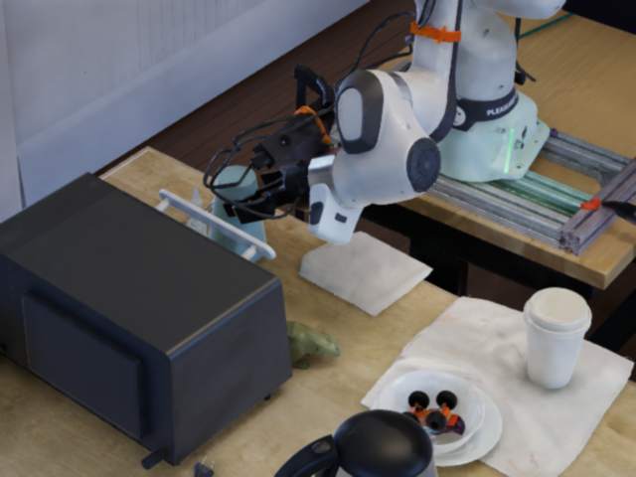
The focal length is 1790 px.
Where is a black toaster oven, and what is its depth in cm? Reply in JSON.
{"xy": [157, 372], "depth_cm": 216.6}
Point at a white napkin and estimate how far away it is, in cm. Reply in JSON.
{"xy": [374, 282], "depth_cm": 257.8}
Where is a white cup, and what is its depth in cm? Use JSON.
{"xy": [550, 353], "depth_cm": 235.3}
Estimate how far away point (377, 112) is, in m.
2.33
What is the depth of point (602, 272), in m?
2.69
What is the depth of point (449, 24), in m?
2.39
